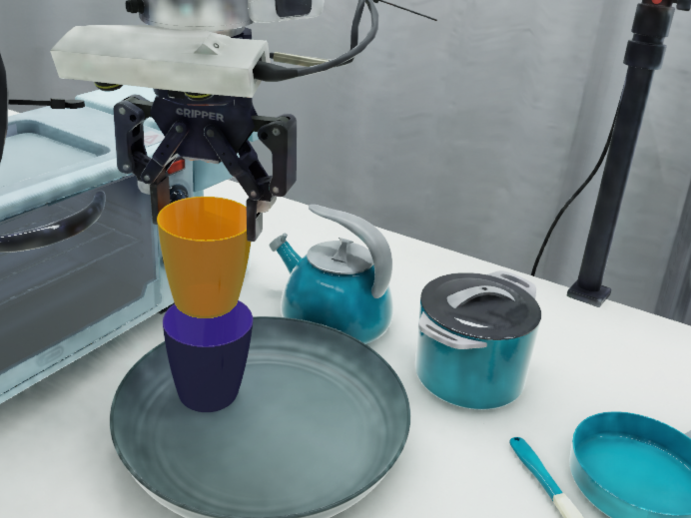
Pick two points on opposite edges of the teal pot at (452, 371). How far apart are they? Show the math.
Real size ~ 10.4 cm
Edge pixels: (416, 350), (528, 370)
Size in pixels = sqrt((528 - 416)**2 + (370 - 350)**2) = 114 px
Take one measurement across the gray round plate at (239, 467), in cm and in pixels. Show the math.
Real size ~ 24.5 cm
Edge pixels: (123, 464), (404, 386)
Size in pixels = sqrt((404 - 123)**2 + (464 - 386)**2) = 292 px
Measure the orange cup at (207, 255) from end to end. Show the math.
Real size ~ 10.4 cm
Edge pixels: (198, 196), (217, 317)
Size in pixels = sqrt((217 - 198)**2 + (317 - 196)**2) = 122 px
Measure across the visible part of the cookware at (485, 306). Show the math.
Real size ~ 11.1 cm
Edge pixels: (421, 294), (541, 318)
Size in pixels = sqrt((541 - 421)**2 + (318 - 294)**2) = 122 px
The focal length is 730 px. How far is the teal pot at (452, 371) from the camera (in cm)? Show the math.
Depth = focal length * real size / size in pixels = 730 * 10.4 / 114 = 66.6 cm
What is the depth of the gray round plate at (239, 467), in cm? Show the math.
Depth = focal length * real size / size in pixels = 730 * 24.5 / 292 = 61.2 cm
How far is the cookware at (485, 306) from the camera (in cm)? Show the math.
Depth = focal length * real size / size in pixels = 730 * 11.1 / 122 = 66.4 cm
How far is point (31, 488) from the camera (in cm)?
56.8
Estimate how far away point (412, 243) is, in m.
0.978
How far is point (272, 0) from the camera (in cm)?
51.8
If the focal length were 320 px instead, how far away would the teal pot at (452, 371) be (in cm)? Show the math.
Depth = focal length * real size / size in pixels = 320 * 10.4 / 114 = 29.2 cm
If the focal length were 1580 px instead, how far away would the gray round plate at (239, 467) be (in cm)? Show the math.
Depth = focal length * real size / size in pixels = 1580 * 24.5 / 292 = 132.6 cm
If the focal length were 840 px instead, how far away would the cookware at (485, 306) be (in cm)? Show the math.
Depth = focal length * real size / size in pixels = 840 * 11.1 / 122 = 76.4 cm
